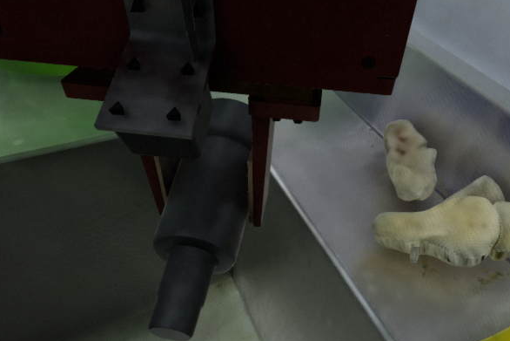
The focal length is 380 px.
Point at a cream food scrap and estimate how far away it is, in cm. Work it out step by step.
Position in the image: (414, 162)
Edge pixels: (386, 163), (435, 156)
Apparent size = sqrt((435 - 386)**2 + (163 - 156)**2) = 49 px
True size ~ 3.1 cm
Depth = focal length * true size / apparent size = 380 * 3.1 / 49 = 24.0 cm
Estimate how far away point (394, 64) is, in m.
0.118
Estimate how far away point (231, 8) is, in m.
0.112
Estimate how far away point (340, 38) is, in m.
0.115
